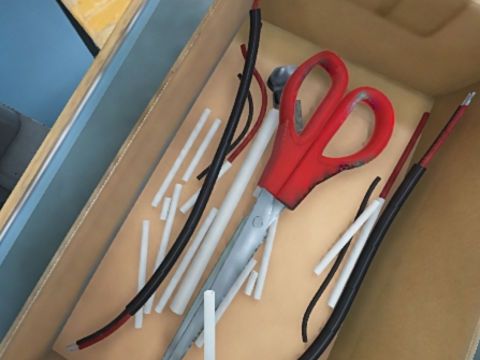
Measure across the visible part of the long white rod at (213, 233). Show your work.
Physical span ≈ 11.5 cm
Opposite edges: (174, 312), (276, 109)
Span in the image = √((276 - 174)² + (312 - 109)²) = 227 px
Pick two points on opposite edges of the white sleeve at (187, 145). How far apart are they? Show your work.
Physical span ≈ 6.0 cm
Opposite edges: (153, 206), (208, 109)
Span in the image = √((208 - 153)² + (206 - 109)²) = 112 px
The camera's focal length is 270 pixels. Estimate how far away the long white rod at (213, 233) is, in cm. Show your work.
Depth = focal length × physical span / span in the image = 270 × 11.5 / 227 = 13.7 cm
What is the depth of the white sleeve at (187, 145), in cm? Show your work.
Depth = focal length × physical span / span in the image = 270 × 6.0 / 112 = 14.5 cm
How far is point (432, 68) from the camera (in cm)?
14.0
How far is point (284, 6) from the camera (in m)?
0.151
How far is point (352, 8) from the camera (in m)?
0.132
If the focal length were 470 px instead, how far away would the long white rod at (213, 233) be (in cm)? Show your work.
Depth = focal length × physical span / span in the image = 470 × 11.5 / 227 = 23.8 cm
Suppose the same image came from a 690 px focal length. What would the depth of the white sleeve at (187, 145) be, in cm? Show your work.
Depth = focal length × physical span / span in the image = 690 × 6.0 / 112 = 37.0 cm
